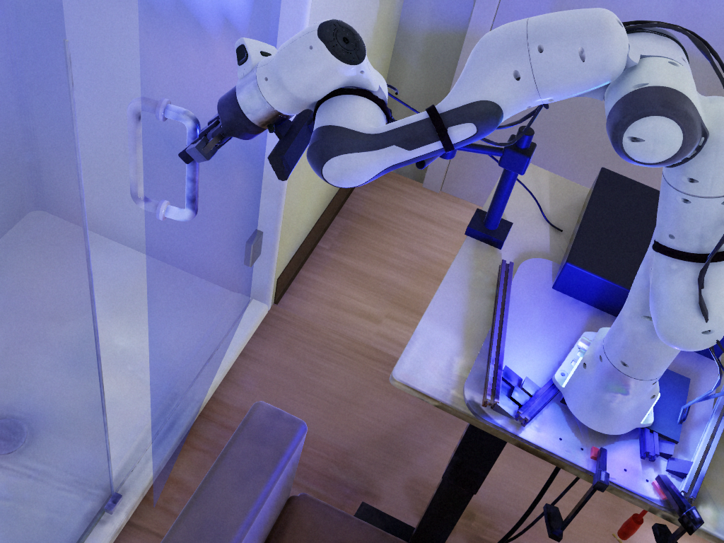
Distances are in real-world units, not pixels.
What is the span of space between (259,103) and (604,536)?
1612 mm

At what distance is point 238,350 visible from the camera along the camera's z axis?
237.3cm

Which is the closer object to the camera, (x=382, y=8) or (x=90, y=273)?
(x=90, y=273)

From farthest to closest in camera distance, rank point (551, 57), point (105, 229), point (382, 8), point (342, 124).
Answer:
point (105, 229), point (382, 8), point (342, 124), point (551, 57)

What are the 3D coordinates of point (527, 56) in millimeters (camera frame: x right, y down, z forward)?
(202, -261, 1013)

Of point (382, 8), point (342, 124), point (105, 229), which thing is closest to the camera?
point (342, 124)

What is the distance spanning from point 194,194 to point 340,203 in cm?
156.5

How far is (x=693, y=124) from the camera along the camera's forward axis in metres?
0.98

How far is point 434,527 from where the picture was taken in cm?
183.9

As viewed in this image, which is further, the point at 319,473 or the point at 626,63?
the point at 319,473

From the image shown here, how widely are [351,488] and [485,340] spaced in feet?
2.56

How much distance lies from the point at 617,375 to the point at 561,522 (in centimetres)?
33.2

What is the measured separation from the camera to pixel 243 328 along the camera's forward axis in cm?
241.9

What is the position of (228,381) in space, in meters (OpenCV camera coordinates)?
(-0.375, 0.308, 2.326)

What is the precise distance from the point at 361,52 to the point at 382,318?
5.144ft

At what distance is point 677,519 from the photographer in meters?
1.40

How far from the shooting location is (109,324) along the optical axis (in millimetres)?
2358

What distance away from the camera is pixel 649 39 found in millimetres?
1053

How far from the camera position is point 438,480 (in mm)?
2222

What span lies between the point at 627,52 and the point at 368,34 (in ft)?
4.74

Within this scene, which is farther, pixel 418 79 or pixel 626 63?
pixel 418 79

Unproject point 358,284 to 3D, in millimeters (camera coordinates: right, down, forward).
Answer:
(-10, 42, 2660)

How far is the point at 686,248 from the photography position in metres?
1.15
